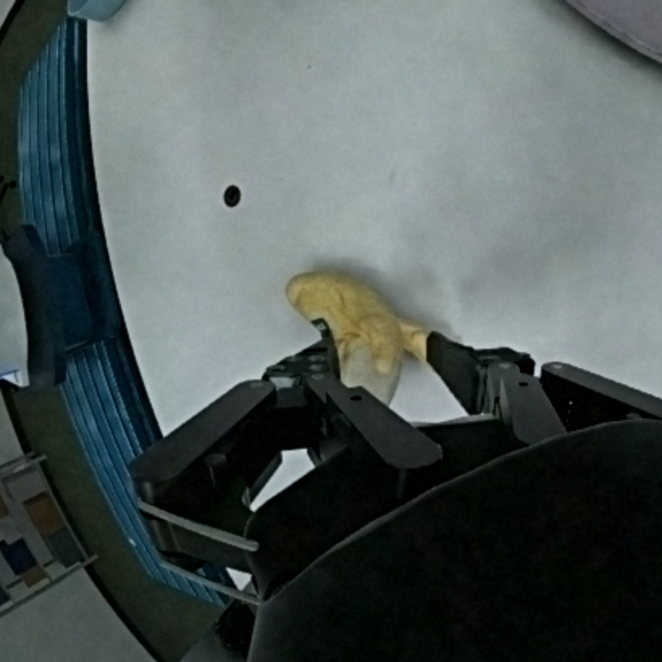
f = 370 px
How does the arm need to move the fingertips, in the gripper frame, to reach pixel (460, 288)?

59mm right, 26mm up and 42mm forward, relative to the hand.

Exercise: find the lateral displacement from the fingertips to pixel (226, 110).

Should be 119mm left.

Pixel (226, 110) — depth?

Around 290mm.

